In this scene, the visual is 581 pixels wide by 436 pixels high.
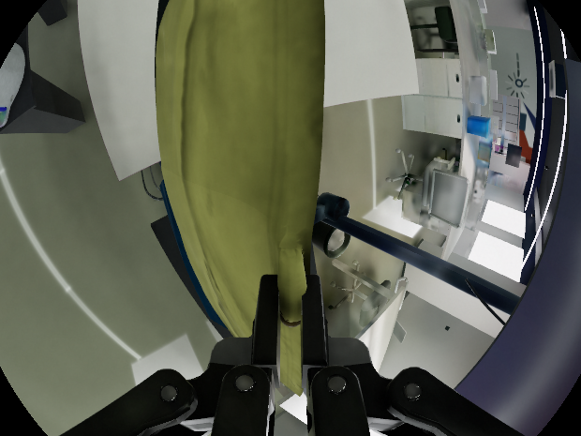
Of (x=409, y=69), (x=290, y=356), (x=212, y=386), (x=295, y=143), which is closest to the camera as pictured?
(x=212, y=386)

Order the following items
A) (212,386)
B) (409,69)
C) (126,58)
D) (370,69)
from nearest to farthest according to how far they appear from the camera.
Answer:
(212,386) < (126,58) < (370,69) < (409,69)

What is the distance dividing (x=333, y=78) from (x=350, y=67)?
96mm

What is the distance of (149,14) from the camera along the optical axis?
235 mm

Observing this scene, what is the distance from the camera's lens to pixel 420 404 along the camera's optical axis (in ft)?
0.107

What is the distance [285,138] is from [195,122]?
72mm

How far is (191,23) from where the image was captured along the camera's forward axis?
0.091 metres

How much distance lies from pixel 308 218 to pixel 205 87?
0.277 feet

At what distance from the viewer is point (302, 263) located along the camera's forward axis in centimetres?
7.3

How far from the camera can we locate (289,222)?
0.243 feet

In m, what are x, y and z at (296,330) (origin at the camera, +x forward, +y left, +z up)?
(0.112, -0.003, -0.061)

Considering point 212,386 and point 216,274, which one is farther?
point 216,274

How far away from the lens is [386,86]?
2.266 ft

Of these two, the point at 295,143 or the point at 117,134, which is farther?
the point at 117,134

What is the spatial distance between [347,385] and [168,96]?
0.671 ft

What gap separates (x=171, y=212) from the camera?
246mm

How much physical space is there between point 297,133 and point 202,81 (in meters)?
0.071

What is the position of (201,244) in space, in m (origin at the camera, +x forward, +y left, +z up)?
(0.171, 0.071, -0.021)

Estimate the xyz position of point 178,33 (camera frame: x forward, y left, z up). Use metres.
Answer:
(0.102, 0.075, 0.124)

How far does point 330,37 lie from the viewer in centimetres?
48.3

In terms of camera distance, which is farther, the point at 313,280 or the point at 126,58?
the point at 126,58

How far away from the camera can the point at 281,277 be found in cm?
7.1
